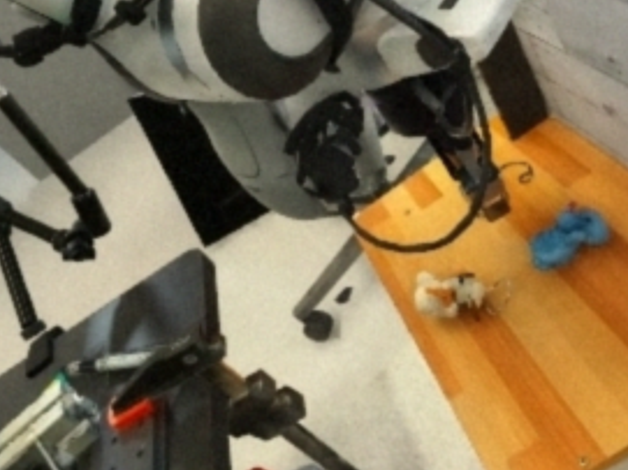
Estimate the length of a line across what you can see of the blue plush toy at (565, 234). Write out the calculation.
True size ≈ 6.2 cm
Edge pixels: (533, 252), (599, 216)
Size in the image = sqrt((599 - 533)^2 + (252 - 216)^2) = 75 px
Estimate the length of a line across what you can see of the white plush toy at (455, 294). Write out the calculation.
True size ≈ 6.1 cm
Edge pixels: (417, 291), (486, 298)
Size in the image = sqrt((486 - 417)^2 + (298 - 291)^2) = 69 px
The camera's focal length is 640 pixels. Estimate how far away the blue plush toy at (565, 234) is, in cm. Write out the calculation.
Distance from the camera = focal length * true size / size in the image = 640 * 6.2 / 75 = 52.9 cm
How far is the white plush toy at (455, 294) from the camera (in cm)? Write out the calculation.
Distance from the camera = focal length * true size / size in the image = 640 * 6.1 / 69 = 56.6 cm
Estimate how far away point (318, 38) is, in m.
0.35
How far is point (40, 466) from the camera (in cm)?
45.9
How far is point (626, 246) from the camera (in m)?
0.53
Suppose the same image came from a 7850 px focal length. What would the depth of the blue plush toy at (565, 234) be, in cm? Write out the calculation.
Distance from the camera = focal length * true size / size in the image = 7850 * 6.2 / 75 = 648.9 cm
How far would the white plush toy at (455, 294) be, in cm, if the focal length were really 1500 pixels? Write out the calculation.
Distance from the camera = focal length * true size / size in the image = 1500 * 6.1 / 69 = 132.6 cm
